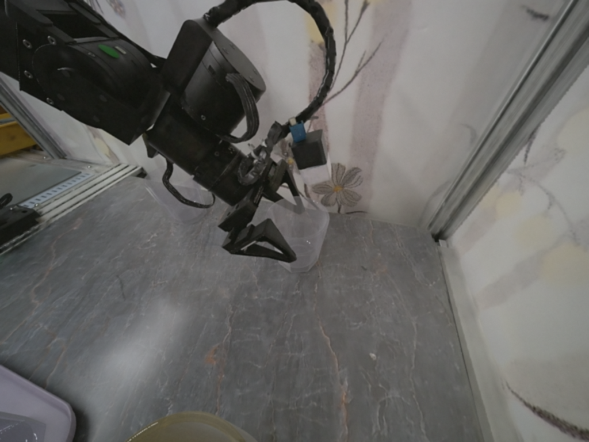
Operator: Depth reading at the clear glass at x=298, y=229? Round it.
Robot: 33 centimetres
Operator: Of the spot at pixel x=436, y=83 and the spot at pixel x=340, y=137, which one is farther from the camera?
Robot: the spot at pixel x=340, y=137
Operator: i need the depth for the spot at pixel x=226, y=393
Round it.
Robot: 21 centimetres
